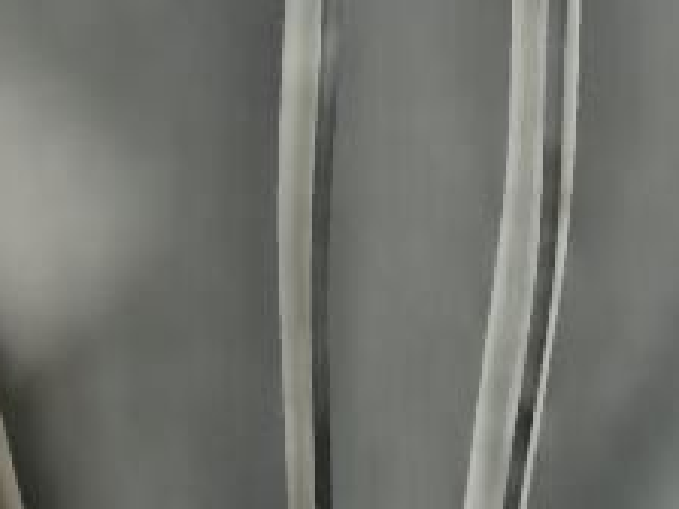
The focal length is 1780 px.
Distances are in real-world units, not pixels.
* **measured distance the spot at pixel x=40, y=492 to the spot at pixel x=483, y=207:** 4.5 cm.
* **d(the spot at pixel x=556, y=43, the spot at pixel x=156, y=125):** 4.4 cm.
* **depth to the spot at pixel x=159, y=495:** 15.2 cm.
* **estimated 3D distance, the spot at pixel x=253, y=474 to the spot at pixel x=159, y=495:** 0.8 cm.
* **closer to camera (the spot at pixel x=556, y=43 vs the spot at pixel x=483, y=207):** The spot at pixel x=556, y=43.
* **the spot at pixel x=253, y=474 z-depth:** 15.2 cm.
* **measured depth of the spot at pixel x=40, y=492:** 15.2 cm.
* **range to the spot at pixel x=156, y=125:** 13.6 cm.
